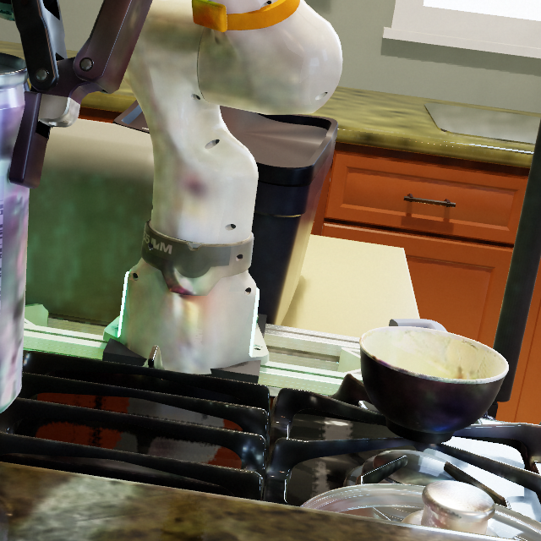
Prompt: teleop here, will the bowl fit between the pads at 50 millimeters open?
Response: no

Prompt: How much distance separates the camera from the bowl?
Response: Maybe 885 millimeters.

